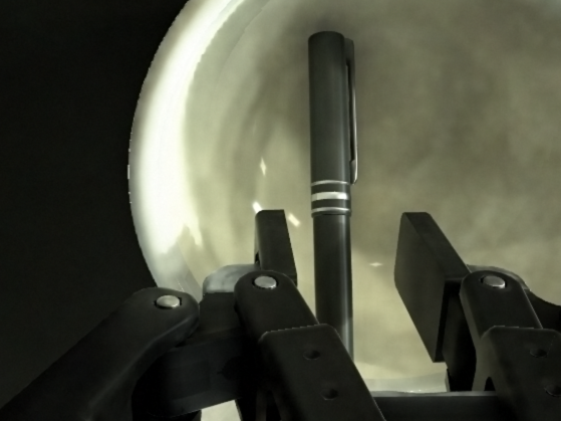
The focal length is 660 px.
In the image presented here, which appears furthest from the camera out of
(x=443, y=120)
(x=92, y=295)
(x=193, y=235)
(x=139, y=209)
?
(x=92, y=295)

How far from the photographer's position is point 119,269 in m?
0.232

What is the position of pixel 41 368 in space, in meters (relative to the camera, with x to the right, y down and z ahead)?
(-0.088, 0.058, 0.245)

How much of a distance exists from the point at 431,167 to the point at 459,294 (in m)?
0.086

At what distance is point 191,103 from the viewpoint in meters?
0.172

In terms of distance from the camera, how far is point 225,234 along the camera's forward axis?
19.3cm

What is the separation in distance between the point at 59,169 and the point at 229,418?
111 millimetres

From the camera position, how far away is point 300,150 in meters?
0.211

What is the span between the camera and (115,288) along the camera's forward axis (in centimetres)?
23.4

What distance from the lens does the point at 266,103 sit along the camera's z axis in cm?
20.1

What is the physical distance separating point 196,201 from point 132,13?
0.063 metres

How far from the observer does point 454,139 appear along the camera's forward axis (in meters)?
0.212

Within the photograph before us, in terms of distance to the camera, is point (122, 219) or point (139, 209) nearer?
point (139, 209)

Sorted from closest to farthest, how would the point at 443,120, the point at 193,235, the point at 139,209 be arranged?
the point at 139,209 < the point at 193,235 < the point at 443,120

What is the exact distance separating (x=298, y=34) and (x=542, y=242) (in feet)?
0.310

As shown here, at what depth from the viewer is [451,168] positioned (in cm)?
21.5

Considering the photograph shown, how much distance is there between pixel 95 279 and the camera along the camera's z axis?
23.2 centimetres

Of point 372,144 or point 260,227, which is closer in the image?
point 260,227

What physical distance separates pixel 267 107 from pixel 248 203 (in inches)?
1.19

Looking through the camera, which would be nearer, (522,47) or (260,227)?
(260,227)

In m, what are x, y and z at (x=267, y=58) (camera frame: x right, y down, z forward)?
(-0.004, -0.044, 0.192)

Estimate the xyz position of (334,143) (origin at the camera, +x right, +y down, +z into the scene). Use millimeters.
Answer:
(15, -18, 179)

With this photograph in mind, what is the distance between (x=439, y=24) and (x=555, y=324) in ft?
0.330
